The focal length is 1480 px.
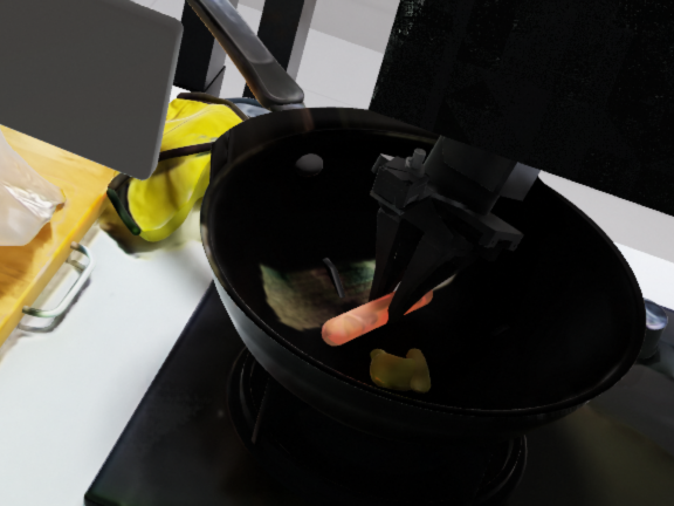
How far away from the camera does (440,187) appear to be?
1.012m

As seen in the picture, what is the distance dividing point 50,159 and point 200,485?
0.353 meters

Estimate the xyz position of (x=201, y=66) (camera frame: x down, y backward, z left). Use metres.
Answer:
(-0.226, -1.796, 0.163)

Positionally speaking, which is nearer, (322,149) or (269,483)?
(269,483)

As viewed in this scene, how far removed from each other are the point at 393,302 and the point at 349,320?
0.044 metres

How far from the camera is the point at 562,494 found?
1.071 metres

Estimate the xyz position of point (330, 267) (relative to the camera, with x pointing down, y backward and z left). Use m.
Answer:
(0.011, -1.116, 0.005)

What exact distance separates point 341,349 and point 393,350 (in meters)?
0.040

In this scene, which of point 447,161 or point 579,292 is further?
point 579,292

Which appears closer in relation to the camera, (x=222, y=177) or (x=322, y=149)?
(x=222, y=177)

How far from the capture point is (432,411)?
0.898 meters

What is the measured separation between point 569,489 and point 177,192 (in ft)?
1.295

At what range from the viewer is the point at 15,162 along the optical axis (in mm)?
1119

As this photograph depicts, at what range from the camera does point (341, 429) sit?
1.034 m

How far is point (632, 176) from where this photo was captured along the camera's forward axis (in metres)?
0.666

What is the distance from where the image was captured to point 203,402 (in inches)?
41.67

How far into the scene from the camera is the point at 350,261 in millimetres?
1132

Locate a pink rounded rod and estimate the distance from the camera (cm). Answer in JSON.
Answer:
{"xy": [341, 323], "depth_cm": 100.3}
